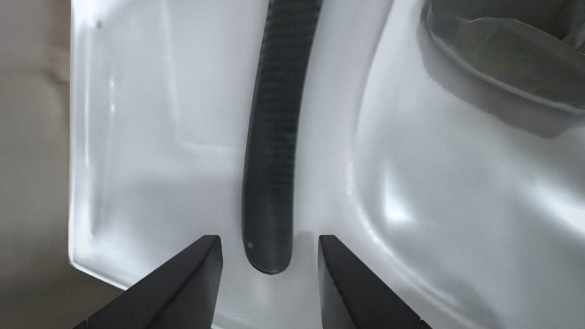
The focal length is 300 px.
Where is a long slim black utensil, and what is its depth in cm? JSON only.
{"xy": [268, 171], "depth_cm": 8.9}
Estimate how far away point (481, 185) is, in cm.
15.8
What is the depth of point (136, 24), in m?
0.093
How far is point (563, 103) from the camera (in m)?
0.154
